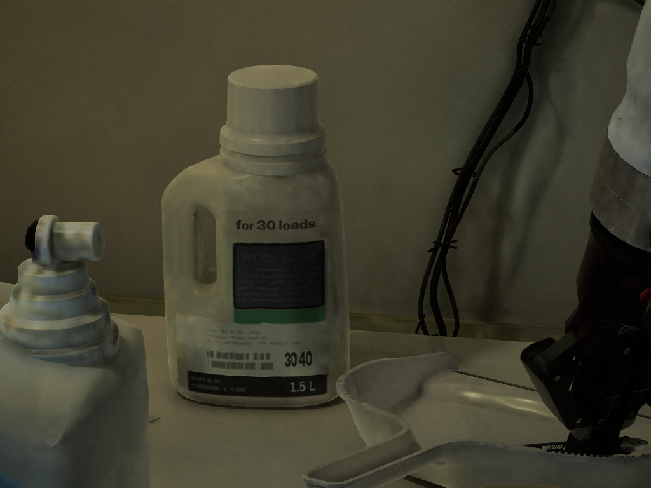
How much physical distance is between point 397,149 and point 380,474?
1.668 feet

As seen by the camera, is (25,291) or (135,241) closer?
(25,291)

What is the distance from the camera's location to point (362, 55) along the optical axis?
1772 millimetres

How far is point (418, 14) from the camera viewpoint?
1754mm

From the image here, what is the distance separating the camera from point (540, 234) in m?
1.79

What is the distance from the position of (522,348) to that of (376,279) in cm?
18.5

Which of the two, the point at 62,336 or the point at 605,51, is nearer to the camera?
the point at 62,336

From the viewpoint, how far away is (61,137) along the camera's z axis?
1.84 meters

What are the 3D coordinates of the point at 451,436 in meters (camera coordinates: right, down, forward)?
(0.082, 0.126, 1.521)

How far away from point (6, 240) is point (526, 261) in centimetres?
42.1

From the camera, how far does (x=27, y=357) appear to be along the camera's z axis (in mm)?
1127

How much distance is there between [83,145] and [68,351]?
0.72m

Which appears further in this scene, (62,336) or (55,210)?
(55,210)

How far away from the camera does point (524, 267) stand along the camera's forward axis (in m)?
1.80

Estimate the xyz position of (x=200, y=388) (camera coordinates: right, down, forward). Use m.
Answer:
(-0.085, 0.098, 1.575)

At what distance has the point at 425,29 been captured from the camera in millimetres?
1756

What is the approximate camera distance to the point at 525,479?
1.39m

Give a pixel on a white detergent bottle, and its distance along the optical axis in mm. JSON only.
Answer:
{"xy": [260, 356], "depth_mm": 1560}
